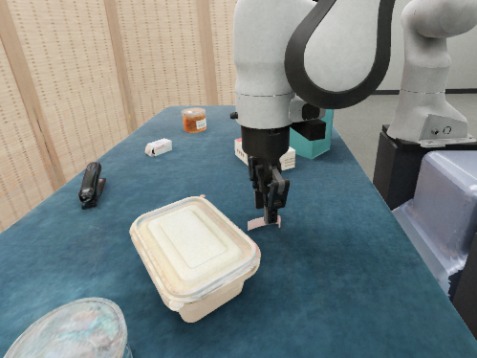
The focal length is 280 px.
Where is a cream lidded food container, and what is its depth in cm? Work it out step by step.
Position in the image: (210, 303)
Edge pixels: (182, 319), (259, 263)
Span in pixels = √((259 − 182)² + (319 − 263)²) = 95 px
Physical span ≈ 11.0 cm
Distance from the camera = focal length × physical span / span in pixels = 280 × 11.0 / 95 = 32.4 cm
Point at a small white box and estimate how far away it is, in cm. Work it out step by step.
Position in the image: (162, 145)
Edge pixels: (145, 152), (172, 143)
Span in pixels = √((172 − 145)² + (152 − 143)²) = 28 px
Physical span ≈ 7.8 cm
Distance from the camera = focal length × physical span / span in pixels = 280 × 7.8 / 28 = 78.0 cm
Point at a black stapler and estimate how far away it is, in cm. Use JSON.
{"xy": [96, 190], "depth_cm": 57.3}
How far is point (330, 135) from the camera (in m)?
0.786
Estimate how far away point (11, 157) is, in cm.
104.5
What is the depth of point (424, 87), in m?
0.750
